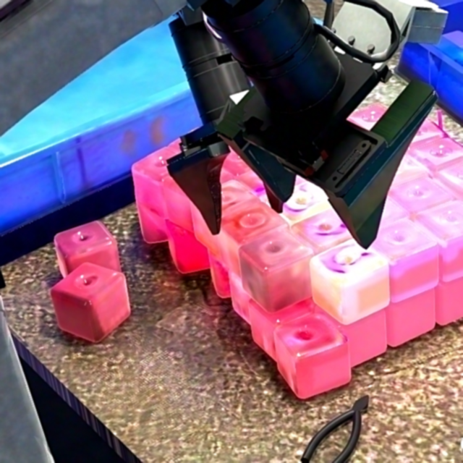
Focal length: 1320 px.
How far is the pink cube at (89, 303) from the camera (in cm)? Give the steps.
Physical span ≈ 8.7 cm
Edges: (59, 327), (124, 276)
Span in pixels = √((124 − 59)² + (327 − 276)²) = 83 px
Distance from the camera = focal length × physical span / span in pixels = 1320 × 8.7 / 83 = 138.4 cm
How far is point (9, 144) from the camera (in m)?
1.642
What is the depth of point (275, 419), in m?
1.220
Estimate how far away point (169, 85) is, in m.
1.734
